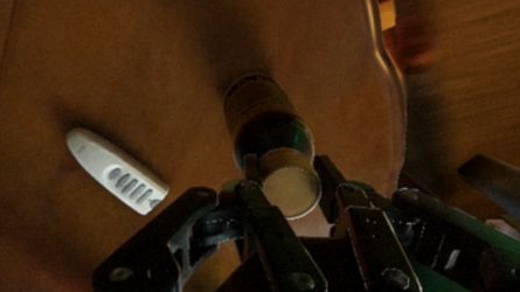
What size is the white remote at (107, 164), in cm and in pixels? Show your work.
Real span ≈ 13.0 cm
Edge pixels: (68, 133), (158, 203)
Apparent span = sqrt((158 - 68)^2 + (203 - 133)^2) = 114 px
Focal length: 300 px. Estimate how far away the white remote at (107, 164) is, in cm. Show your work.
Depth = focal length * real span / apparent span = 300 * 13.0 / 114 = 34.2 cm
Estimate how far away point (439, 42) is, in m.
1.044
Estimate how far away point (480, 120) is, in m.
1.169
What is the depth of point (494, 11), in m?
1.008
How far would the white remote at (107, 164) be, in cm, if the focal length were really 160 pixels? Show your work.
Depth = focal length * real span / apparent span = 160 * 13.0 / 114 = 18.2 cm
